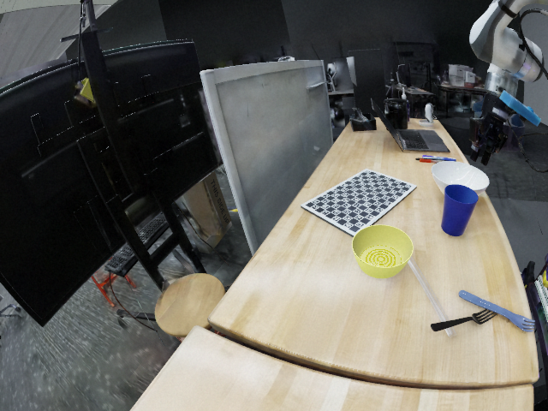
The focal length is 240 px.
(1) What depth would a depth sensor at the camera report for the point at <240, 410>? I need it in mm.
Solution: 240 millimetres
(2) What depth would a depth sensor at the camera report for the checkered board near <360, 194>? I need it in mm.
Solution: 636 millimetres
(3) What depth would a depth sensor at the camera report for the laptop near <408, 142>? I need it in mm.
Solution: 890 millimetres
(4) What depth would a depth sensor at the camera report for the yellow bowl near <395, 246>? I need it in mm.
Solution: 438 millimetres
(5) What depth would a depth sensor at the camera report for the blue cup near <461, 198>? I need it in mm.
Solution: 428 millimetres
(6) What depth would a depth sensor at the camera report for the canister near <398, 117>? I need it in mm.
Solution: 1035 millimetres
